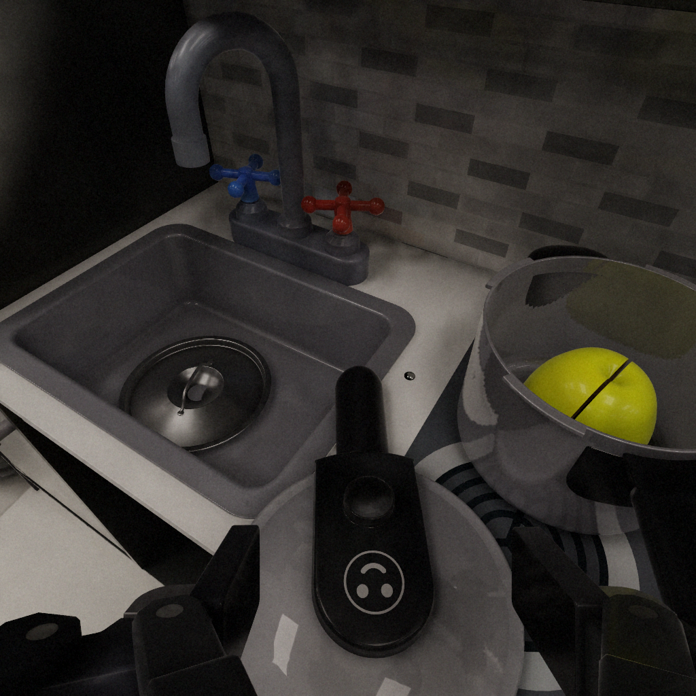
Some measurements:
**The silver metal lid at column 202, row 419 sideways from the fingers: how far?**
left: 12.1 cm

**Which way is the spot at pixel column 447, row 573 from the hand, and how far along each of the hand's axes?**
right: 3.3 cm, down: 4.0 cm, forward: 7.2 cm

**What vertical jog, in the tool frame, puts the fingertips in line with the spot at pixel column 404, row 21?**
up: 26.6 cm

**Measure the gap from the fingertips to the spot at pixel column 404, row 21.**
31.6 cm

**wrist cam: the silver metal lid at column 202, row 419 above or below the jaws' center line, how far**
up: 0.2 cm

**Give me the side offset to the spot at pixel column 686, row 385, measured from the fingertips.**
right: 16.8 cm

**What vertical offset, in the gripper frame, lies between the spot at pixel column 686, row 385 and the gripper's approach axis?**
up: 3.8 cm

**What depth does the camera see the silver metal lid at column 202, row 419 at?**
35.7 cm

